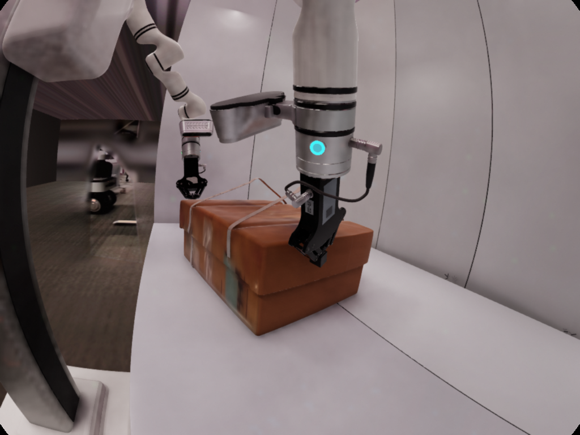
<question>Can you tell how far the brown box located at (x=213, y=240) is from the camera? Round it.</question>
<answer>Approx. 43cm</answer>
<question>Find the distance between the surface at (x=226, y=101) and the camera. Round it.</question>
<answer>Approx. 23cm</answer>
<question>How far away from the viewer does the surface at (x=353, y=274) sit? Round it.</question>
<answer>Approx. 48cm</answer>
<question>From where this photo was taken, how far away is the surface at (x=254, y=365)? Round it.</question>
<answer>Approx. 28cm</answer>
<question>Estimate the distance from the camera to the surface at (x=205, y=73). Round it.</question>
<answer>Approx. 85cm</answer>
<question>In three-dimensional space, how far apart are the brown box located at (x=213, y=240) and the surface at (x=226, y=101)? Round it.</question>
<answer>Approx. 27cm</answer>
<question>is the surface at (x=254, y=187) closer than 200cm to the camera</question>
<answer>Yes</answer>
